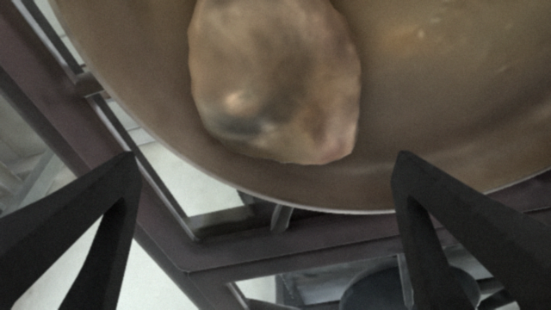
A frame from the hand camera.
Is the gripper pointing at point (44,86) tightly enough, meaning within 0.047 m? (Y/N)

N

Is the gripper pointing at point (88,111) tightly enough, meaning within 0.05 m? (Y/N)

N

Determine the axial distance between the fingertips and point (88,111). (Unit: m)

0.056 m

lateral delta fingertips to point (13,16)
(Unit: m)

0.098 m to the left

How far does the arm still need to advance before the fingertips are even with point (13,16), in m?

0.056 m

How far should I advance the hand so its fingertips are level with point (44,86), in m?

0.056 m

